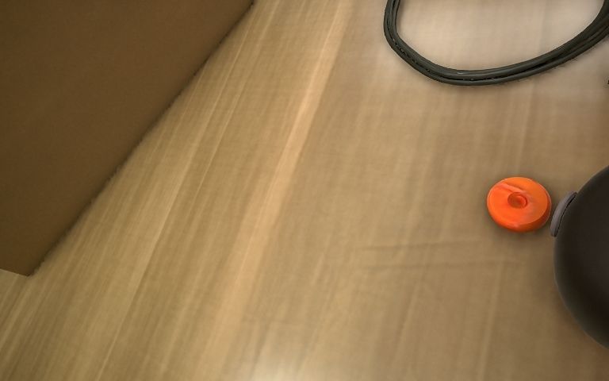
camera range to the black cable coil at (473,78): 13 inches
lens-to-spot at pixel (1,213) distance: 18 inches
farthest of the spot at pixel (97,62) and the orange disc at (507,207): the spot at pixel (97,62)
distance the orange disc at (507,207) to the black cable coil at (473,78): 5 inches
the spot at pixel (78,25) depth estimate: 16 inches
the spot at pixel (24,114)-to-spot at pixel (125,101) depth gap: 3 inches
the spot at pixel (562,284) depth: 8 inches
